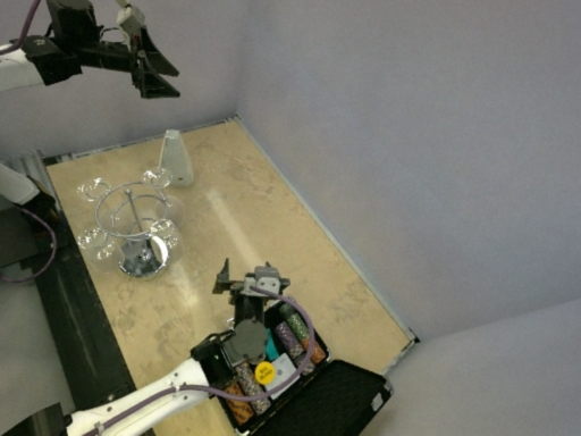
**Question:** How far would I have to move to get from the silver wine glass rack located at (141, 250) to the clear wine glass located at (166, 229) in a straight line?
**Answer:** Close to 0.215 m.

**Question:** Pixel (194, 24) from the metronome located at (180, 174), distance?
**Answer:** About 0.484 m.

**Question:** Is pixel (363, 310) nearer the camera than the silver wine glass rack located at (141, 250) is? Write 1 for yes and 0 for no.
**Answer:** 0

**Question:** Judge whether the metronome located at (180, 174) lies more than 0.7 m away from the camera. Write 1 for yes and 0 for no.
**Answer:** 1

